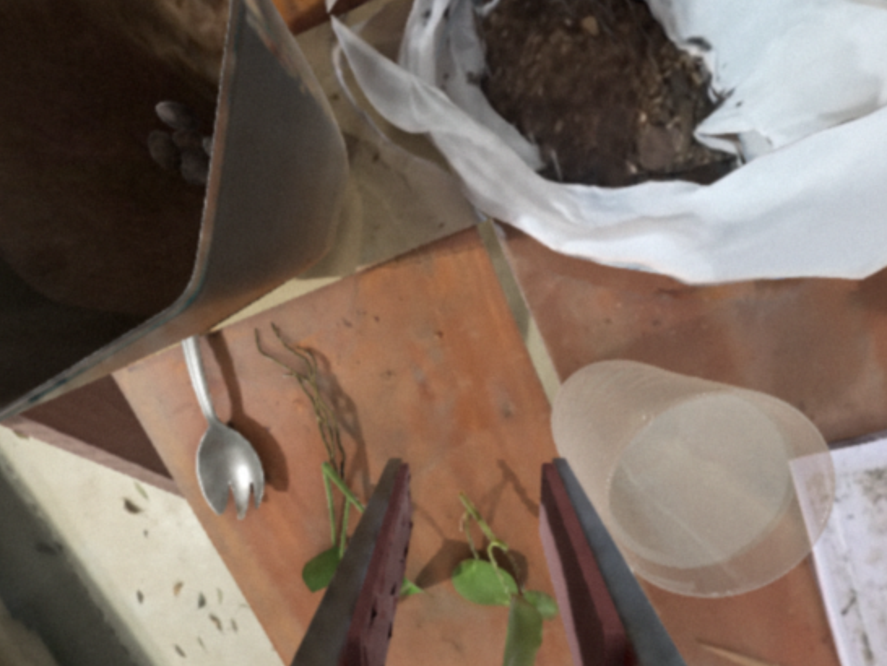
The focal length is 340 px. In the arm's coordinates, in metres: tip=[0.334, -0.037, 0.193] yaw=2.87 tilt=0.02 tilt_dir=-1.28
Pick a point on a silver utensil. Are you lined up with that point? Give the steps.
Silver utensil: pixel (215, 449)
Spot straight below the gripper: (473, 352)
Offset right in the picture ≈ -0.188 m
Offset up in the picture ≈ -0.072 m
Picture right, in the arm's axes = (cos(yaw), sin(yaw)) = (cos(2.87), sin(2.87)) = (-0.963, 0.268)
Picture up, in the arm's axes = (-sin(yaw), cos(yaw)) = (-0.268, -0.963)
Move = offset right × picture right + offset up × picture up = -0.188 × (-0.963, 0.268) + (-0.072) × (-0.268, -0.963) = (0.200, 0.019) m
Goal = tip + move = (0.334, -0.037) + (0.200, 0.019) = (0.534, -0.018) m
Distance to move = √(0.200² + 0.019²) = 0.201 m
Lined up (within 0.02 m)? 0.201 ≥ 0.02, so no
